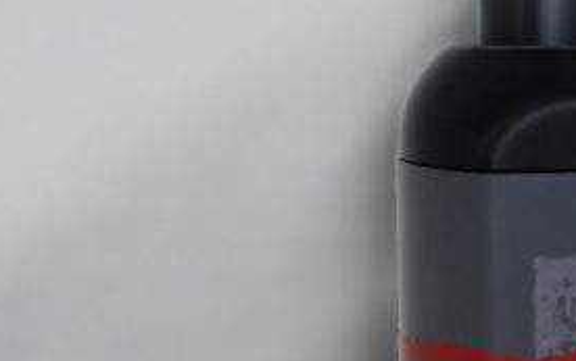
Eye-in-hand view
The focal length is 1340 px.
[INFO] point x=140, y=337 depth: 17 centimetres
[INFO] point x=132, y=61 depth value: 16 centimetres
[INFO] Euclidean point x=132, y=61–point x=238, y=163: 2 centimetres
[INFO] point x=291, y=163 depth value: 16 centimetres
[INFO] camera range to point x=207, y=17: 16 centimetres
